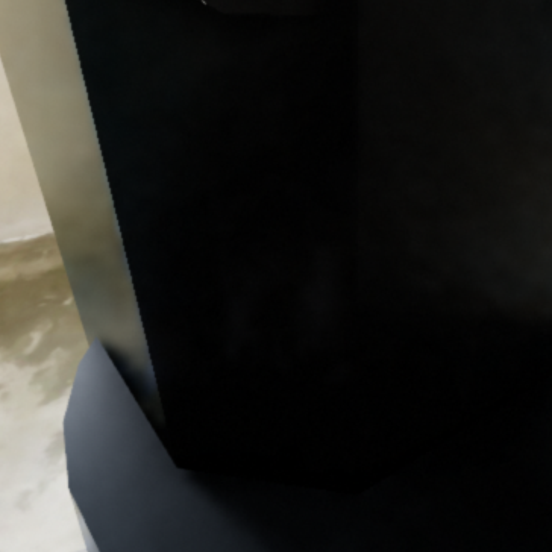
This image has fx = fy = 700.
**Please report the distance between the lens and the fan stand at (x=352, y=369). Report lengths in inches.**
1.4

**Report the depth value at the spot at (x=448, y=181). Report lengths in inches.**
1.3

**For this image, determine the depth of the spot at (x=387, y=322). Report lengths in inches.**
1.4

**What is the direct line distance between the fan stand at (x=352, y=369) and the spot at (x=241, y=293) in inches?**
0.3

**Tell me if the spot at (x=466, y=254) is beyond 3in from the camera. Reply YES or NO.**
NO.

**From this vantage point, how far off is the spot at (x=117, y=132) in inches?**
1.2

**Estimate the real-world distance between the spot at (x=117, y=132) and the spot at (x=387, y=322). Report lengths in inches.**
0.6

